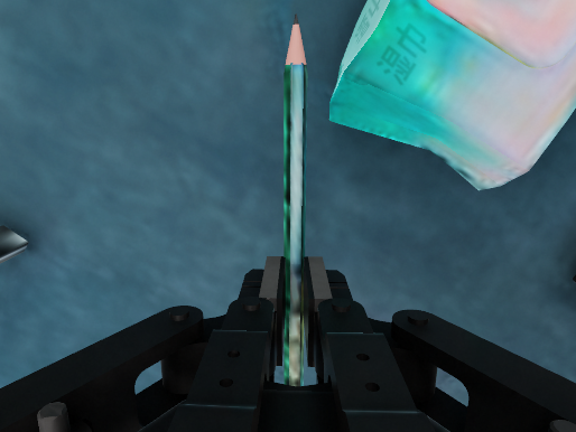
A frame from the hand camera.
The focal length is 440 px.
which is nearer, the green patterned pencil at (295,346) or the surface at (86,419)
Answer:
surface at (86,419)
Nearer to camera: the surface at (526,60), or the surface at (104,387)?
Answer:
surface at (104,387)
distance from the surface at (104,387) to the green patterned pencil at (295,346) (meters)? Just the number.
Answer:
0.086
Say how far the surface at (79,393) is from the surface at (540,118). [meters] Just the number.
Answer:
0.189
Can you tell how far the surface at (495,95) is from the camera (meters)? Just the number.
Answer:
0.181
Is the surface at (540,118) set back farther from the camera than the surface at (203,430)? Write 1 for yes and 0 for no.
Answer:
1
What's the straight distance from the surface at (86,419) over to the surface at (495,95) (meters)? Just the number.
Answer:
0.180
